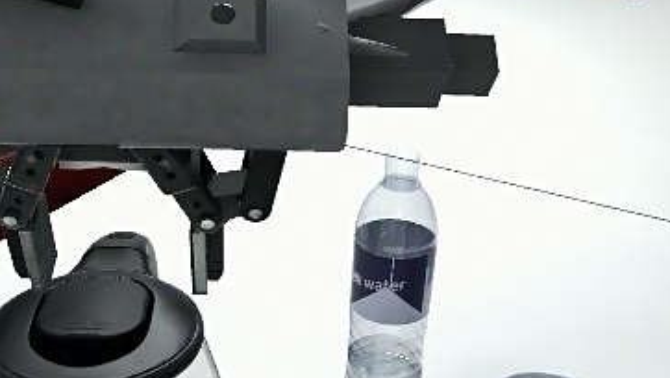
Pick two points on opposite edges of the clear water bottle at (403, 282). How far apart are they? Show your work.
Actual size ≈ 6.1 cm
Opposite edges: (351, 278), (432, 285)
Size in pixels = √((432 − 351)² + (285 − 278)²) = 81 px
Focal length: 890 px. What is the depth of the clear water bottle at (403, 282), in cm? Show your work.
Distance = focal length × actual size / size in pixels = 890 × 6.1 / 81 = 67.0 cm
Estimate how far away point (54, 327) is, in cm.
43.8
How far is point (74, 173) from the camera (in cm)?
116.8
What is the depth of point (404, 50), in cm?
20.3
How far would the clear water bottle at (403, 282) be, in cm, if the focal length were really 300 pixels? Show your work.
Distance = focal length × actual size / size in pixels = 300 × 6.1 / 81 = 22.6 cm
